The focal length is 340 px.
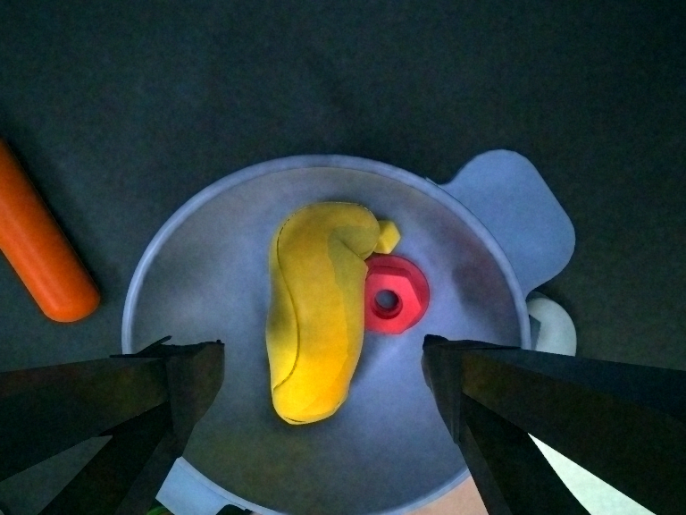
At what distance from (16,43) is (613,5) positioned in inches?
8.88

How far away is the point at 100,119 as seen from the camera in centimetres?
13.8

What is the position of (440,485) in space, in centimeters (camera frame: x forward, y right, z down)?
(10.9, 3.1, 7.3)

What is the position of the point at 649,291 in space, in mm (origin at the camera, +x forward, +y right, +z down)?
(148, 134, 15)

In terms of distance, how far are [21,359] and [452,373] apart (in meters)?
0.202

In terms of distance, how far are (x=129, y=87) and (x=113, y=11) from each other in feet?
0.087

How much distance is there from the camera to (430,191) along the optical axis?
86 mm

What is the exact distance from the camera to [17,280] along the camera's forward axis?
155 mm

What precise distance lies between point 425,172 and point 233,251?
0.274 feet

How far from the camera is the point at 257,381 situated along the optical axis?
14.8 centimetres

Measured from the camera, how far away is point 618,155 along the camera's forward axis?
136 millimetres

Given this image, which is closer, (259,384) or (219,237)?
(219,237)

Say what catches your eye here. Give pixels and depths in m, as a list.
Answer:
- orange screwdriver (50,281): 0.134 m
- red toy (397,273): 0.133 m
- yellow toy banana (318,261): 0.106 m

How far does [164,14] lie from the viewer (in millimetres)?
129

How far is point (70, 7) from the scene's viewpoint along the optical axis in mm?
129

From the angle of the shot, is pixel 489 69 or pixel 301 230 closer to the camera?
pixel 301 230

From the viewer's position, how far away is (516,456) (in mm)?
66
